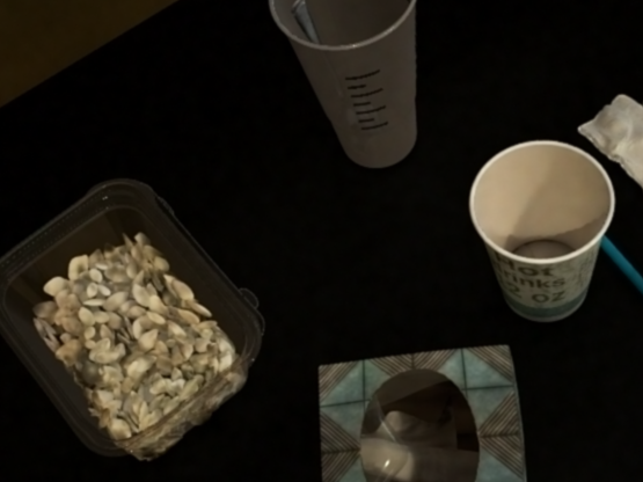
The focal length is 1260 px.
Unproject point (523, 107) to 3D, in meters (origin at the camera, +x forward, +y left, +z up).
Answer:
(0.957, -0.153, 0.102)

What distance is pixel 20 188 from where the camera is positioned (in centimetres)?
100.1

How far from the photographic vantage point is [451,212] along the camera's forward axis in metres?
0.923

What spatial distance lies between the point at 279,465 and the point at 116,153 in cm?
29.8

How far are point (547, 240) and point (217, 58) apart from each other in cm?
31.9

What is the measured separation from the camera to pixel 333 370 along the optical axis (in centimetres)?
73.3

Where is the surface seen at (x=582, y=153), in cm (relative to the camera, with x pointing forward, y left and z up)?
(79.5, -16.5, 5.5)

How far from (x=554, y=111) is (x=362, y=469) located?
1.219 feet

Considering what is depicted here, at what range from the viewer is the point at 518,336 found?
0.866 m

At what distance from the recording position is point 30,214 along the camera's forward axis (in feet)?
3.236

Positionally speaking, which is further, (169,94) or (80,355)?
(169,94)

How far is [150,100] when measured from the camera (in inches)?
40.22

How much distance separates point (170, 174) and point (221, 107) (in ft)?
0.231

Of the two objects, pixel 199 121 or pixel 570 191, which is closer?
pixel 570 191

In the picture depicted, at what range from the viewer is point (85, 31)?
104.2cm

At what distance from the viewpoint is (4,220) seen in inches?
38.89

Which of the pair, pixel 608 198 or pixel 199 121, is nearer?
pixel 608 198
